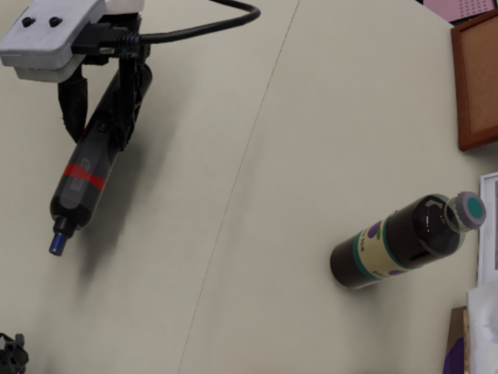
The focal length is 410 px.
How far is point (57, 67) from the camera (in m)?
0.18
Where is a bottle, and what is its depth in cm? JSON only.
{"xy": [426, 225], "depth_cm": 28.6}
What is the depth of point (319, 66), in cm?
50.2
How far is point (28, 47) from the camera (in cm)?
16.7
